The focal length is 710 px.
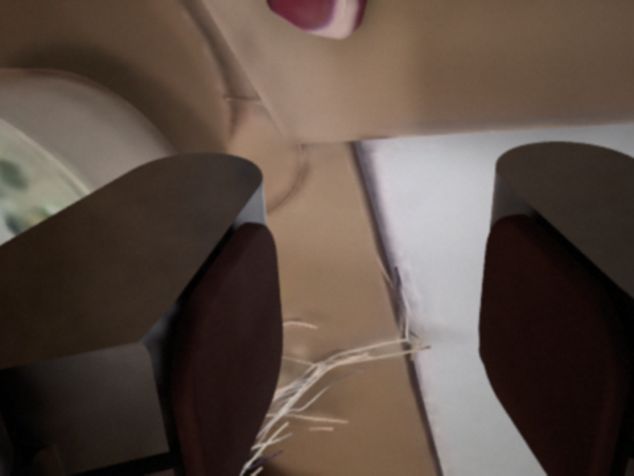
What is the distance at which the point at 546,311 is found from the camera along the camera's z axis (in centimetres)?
8.5

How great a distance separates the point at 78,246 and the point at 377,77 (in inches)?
4.31

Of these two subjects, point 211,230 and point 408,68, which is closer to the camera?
point 211,230

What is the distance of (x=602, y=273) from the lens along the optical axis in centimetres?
7.6

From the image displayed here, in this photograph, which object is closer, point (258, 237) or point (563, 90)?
point (258, 237)

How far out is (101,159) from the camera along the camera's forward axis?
199 millimetres

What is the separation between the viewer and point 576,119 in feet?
0.54

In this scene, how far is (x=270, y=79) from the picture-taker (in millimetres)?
191

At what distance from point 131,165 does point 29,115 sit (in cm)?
3.0

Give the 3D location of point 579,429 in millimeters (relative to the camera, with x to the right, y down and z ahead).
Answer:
(30, 22, 81)

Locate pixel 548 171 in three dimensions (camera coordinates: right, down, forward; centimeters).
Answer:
(3.2, -0.9, 9.8)

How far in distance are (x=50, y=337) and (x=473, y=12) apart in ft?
0.40

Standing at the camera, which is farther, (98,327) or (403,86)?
(403,86)

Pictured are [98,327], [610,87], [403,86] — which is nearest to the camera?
[98,327]

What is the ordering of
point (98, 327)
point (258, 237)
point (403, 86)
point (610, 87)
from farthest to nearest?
1. point (403, 86)
2. point (610, 87)
3. point (258, 237)
4. point (98, 327)

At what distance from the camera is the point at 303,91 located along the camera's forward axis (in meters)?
0.19

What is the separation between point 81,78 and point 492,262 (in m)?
0.17

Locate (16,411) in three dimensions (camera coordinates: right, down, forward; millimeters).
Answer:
(-29, 17, 69)

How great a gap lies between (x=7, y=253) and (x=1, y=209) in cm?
17.9

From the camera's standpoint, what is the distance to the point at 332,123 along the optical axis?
0.19m

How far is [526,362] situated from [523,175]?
0.03 metres

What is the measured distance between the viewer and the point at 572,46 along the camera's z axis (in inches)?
6.03

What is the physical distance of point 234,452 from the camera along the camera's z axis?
9.0 cm
